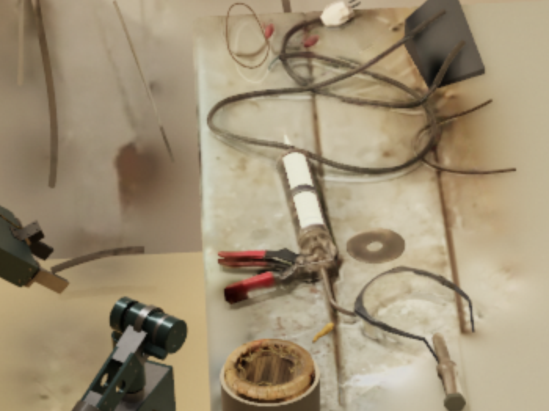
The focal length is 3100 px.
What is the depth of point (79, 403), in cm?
387.0
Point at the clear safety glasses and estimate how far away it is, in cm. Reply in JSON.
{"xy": [367, 295], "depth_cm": 463.3}
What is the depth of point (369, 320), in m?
4.566
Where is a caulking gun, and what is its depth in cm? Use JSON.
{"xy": [301, 269], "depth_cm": 468.4}
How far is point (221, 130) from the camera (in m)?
5.001
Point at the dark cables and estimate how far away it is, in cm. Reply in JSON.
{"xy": [254, 94], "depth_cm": 510.1}
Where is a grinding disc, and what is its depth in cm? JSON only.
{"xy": [381, 256], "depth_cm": 476.0}
